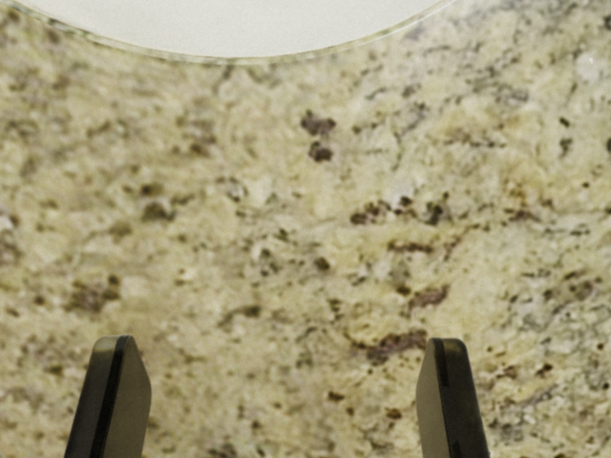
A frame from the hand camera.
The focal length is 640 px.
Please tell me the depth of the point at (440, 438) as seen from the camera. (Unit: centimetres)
10.6 cm.
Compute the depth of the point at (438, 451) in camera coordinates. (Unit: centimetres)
10.8 cm.
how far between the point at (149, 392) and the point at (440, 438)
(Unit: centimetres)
5.8 cm.
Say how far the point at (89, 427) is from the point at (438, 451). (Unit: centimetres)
5.7 cm.
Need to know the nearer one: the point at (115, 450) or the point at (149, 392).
The point at (115, 450).
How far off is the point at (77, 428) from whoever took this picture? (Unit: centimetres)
10.1 cm.
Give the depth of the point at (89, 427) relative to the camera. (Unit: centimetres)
10.1 cm.
